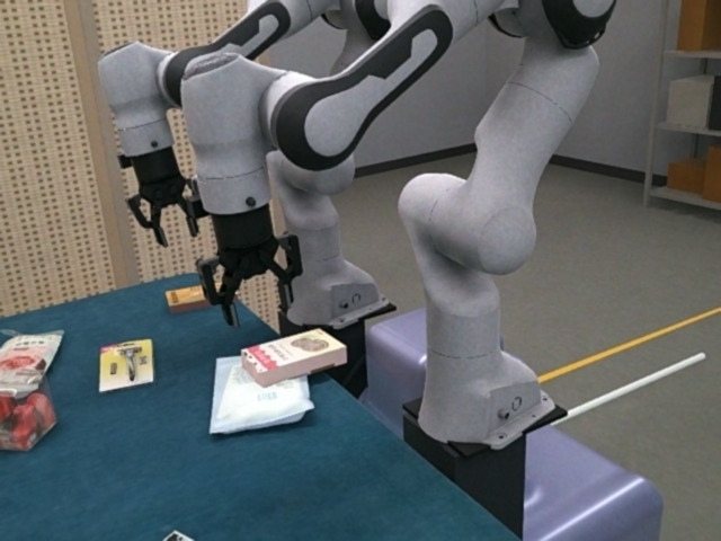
Input: Tell me how far it is between the razor blister pack at (x=115, y=370) and the point at (x=551, y=415).
Output: 79.3 centimeters
Input: What's the z-distance of the point at (x=291, y=493) from the camera?
Output: 100.0 centimeters
Input: Estimate depth: the white plastic bag at (x=240, y=411).
Output: 115.7 centimeters
Input: What's the depth of the point at (x=341, y=508) in this frame?
Output: 96.4 centimeters
Input: distance camera the point at (x=490, y=157)
Output: 95.9 centimeters
Input: which one closer to camera, the point at (x=551, y=415) or the point at (x=112, y=166)?
Output: the point at (x=551, y=415)
Input: how far away is the razor blister pack at (x=115, y=370) from the camera in this shot
Output: 134.4 centimeters
Input: Quick one: depth of the point at (x=157, y=220)?
Output: 126.6 centimeters
